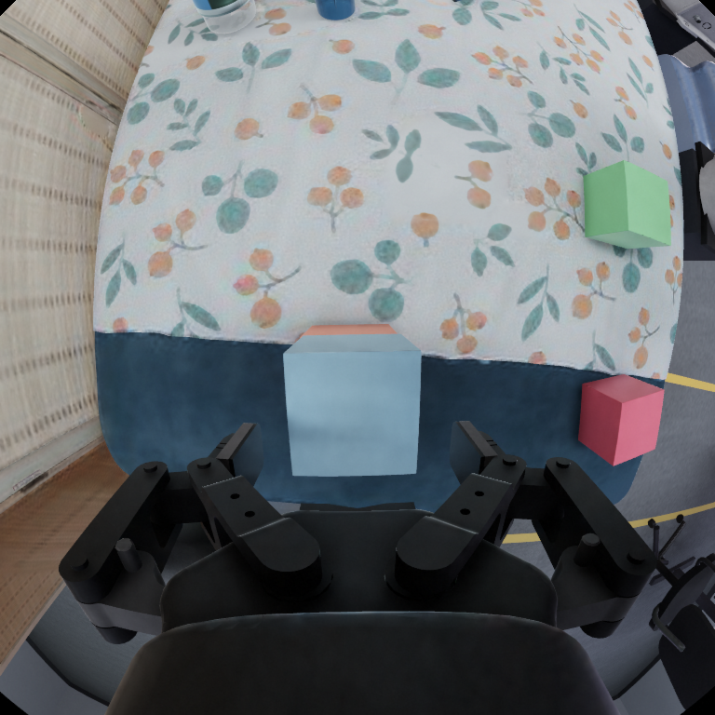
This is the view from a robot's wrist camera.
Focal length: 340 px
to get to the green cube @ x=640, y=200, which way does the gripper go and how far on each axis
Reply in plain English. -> The displacement from the fingertips to the green cube @ x=640, y=200 in the end-effector frame is 264 millimetres to the right, 167 millimetres up and 94 millimetres forward.
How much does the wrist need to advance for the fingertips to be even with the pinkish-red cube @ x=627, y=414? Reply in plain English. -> Along the tool axis, the pinkish-red cube @ x=627, y=414 sits beyond the tool tip by 94 millimetres.
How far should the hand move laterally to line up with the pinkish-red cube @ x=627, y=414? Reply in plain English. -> The TCP must translate sideways to align with the pinkish-red cube @ x=627, y=414, by 264 millimetres to the right.
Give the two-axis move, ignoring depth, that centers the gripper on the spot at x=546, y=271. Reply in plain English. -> In the plane perpendicular to the gripper's axis, the tool must move to align with the spot at x=546, y=271 by 191 millimetres to the right and 92 millimetres up.
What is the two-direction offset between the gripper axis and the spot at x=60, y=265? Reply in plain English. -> The alignment correction needed for the spot at x=60, y=265 in the tool frame is 365 millimetres to the left and 119 millimetres up.
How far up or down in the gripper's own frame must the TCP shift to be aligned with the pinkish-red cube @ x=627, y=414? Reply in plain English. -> In gripper coordinates, the vertical correction needed to align with the pinkish-red cube @ x=627, y=414 is 38 millimetres down.
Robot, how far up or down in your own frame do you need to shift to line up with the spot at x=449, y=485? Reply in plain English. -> To line the gripper up with the spot at x=449, y=485 in its own frame, it must move 136 millimetres down.
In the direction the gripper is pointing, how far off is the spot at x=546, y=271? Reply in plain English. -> The fingertips would come level with the spot at x=546, y=271 after a forward move of 164 millimetres.
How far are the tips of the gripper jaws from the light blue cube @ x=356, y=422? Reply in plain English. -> The gap from the gripper tips to the light blue cube @ x=356, y=422 is around 23 millimetres.
